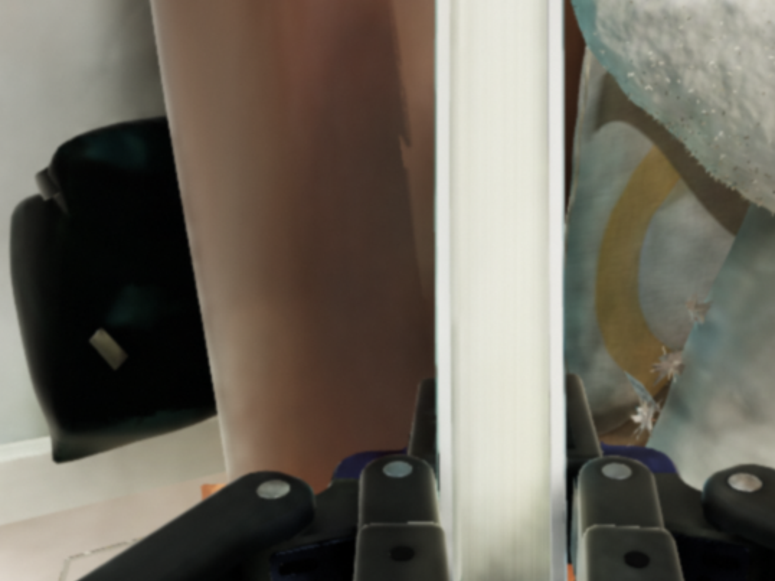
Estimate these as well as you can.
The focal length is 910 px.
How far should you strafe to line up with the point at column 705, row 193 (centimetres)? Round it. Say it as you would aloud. Right by eight centimetres.
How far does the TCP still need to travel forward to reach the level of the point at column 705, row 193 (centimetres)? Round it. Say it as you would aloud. Fourteen centimetres.
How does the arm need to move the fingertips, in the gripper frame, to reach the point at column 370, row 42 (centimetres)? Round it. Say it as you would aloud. Left by five centimetres / up by six centimetres / forward by twenty-six centimetres.
